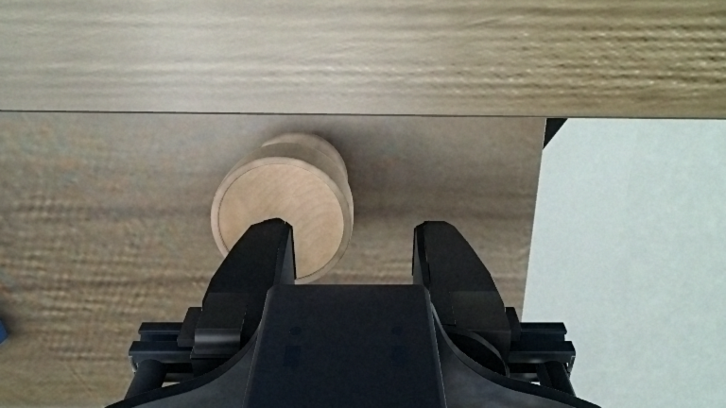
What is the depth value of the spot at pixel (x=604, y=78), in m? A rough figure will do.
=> About 0.11m
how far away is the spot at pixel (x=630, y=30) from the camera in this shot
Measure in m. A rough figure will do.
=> About 0.11m
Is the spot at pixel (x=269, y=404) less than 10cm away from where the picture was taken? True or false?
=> True
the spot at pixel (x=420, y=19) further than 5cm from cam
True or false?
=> True
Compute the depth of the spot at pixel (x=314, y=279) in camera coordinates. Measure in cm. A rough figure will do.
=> About 20cm
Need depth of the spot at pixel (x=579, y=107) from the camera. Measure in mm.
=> About 111mm
